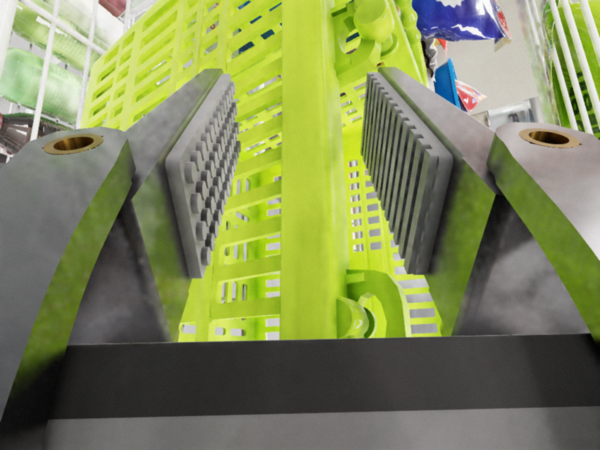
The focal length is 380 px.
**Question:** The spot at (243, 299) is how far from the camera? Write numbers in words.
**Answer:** three hundred fifty-three millimetres

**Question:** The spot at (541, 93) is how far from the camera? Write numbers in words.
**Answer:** two hundred ninety-seven millimetres

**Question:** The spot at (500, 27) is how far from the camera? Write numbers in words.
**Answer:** three hundred sixteen millimetres

